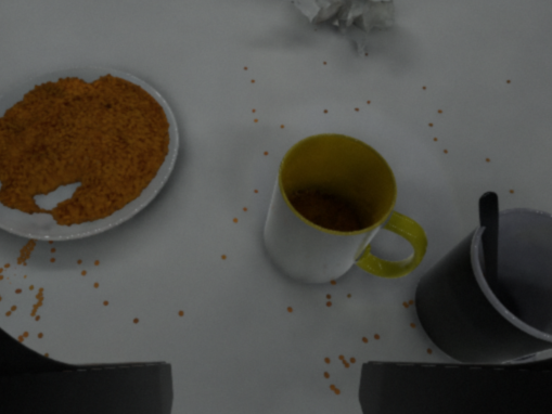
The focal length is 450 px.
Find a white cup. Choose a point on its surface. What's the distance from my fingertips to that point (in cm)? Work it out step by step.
Where the fingertips would meet: at (266, 378), depth ~ 11.5 cm
White cup: at (321, 232), depth ~ 29.3 cm
Ahead = object depth - fingertip depth = 29.3 - 11.5 = 17.8 cm
Right of the fingertips ~ 4.6 cm
Down from the fingertips ~ -1.9 cm
Straight-line distance = sqrt(ahead**2 + right**2 + down**2) = sqrt(17.8**2 + 4.6**2 + (-1.9)**2) = 18.5 cm
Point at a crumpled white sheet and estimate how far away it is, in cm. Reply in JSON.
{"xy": [367, 8], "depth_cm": 51.5}
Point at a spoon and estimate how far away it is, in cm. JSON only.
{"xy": [491, 250], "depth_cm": 30.5}
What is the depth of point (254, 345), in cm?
34.7
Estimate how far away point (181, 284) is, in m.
0.367
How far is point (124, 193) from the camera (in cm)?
39.2
